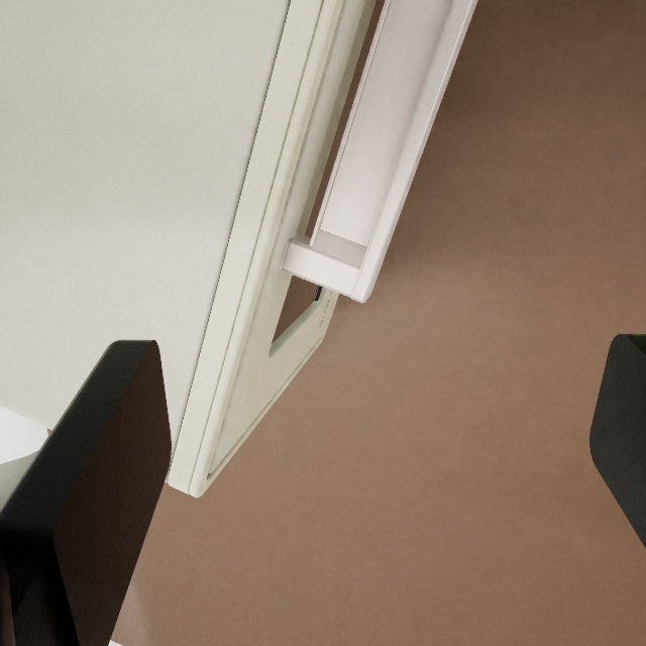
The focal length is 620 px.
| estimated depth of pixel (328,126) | 19.1 centimetres |
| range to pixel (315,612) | 48.0 centimetres |
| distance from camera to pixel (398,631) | 46.4 centimetres |
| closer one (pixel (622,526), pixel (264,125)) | pixel (264,125) |
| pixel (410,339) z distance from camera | 39.1 centimetres |
